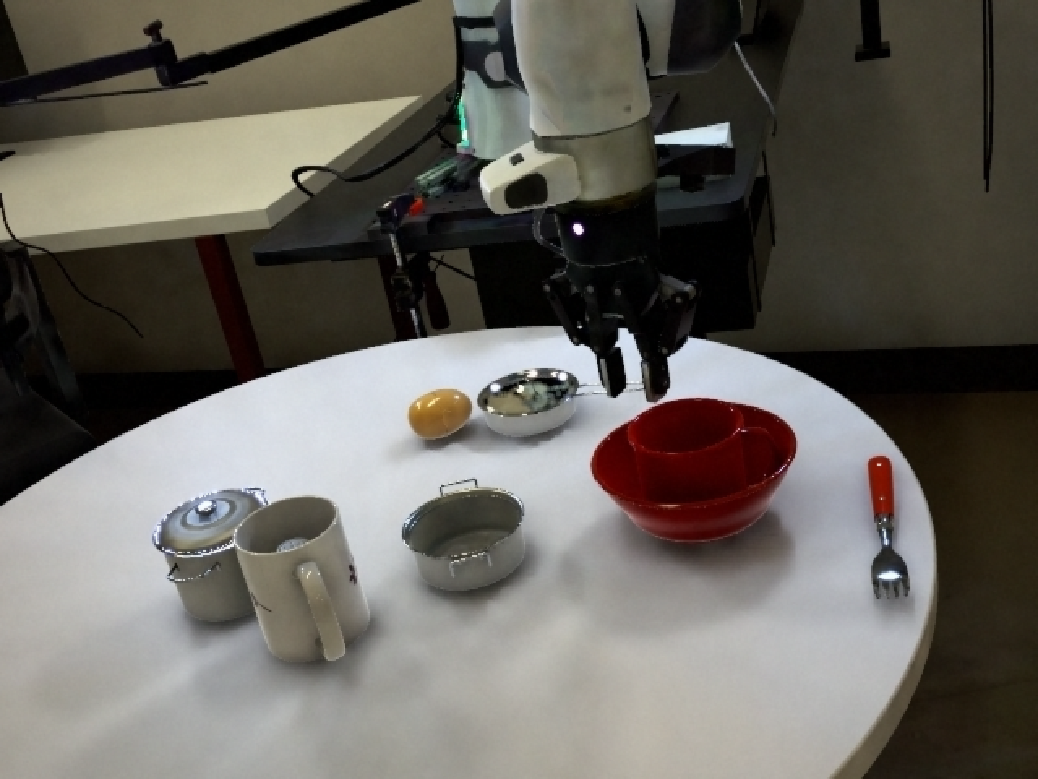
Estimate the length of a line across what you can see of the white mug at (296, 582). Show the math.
Physical size: about 8.0 cm
Edge pixels: (251, 598), (355, 563)
Size in pixels = sqrt((355 - 251)^2 + (598 - 563)^2) = 110 px
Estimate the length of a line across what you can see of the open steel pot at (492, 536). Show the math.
Physical size: about 9.6 cm
Edge pixels: (402, 537), (522, 532)
Size in pixels = sqrt((522 - 402)^2 + (537 - 532)^2) = 120 px
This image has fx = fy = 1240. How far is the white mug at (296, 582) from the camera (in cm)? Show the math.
Depth = focal length * physical size / size in pixels = 1240 * 8.0 / 110 = 90.2 cm
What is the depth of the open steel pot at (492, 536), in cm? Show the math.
Depth = focal length * physical size / size in pixels = 1240 * 9.6 / 120 = 99.2 cm
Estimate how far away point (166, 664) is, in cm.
96.4
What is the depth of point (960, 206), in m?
2.432
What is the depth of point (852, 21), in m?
2.334
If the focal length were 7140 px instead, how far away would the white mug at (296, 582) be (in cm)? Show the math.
Depth = focal length * physical size / size in pixels = 7140 * 8.0 / 110 = 519.3 cm
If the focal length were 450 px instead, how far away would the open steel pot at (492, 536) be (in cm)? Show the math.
Depth = focal length * physical size / size in pixels = 450 * 9.6 / 120 = 36.0 cm
